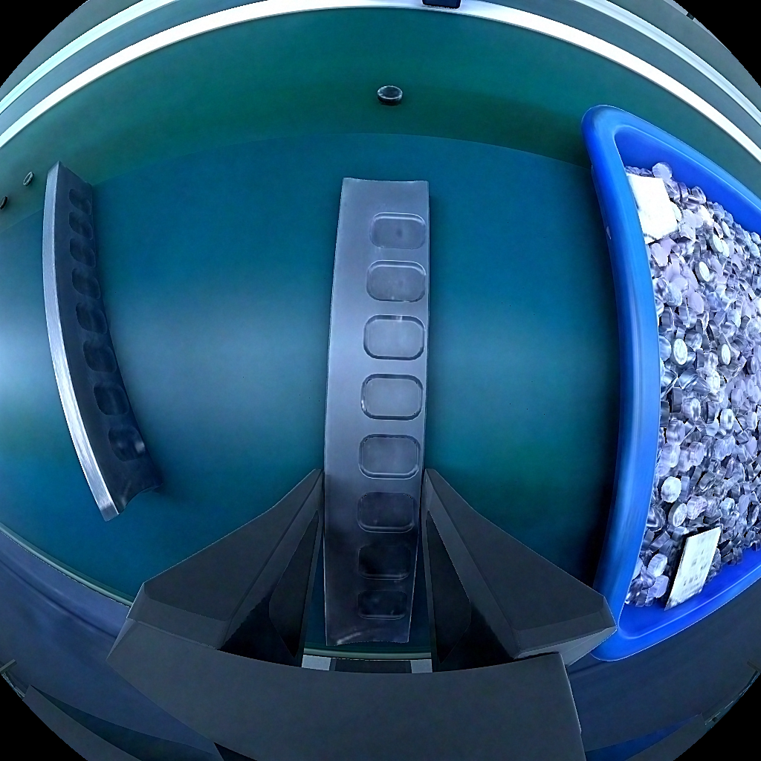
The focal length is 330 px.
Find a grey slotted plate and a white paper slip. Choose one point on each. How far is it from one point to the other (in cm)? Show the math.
Grey slotted plate: pixel (383, 434), depth ≈ 10.8 cm
White paper slip: pixel (696, 559), depth ≈ 9.2 cm
Gap in the image plane ≈ 17.1 cm
Depth gap = 10.8 - 9.2 = 1.6 cm
Distance = sqrt(gap in the image plane^2 + depth gap^2) = sqrt(17.1^2 + 1.6^2) = 17.2 cm
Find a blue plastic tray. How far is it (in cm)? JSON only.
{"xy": [616, 132], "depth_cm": 9.6}
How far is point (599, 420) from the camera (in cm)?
11.9
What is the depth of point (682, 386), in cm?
10.9
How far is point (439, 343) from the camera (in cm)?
12.0
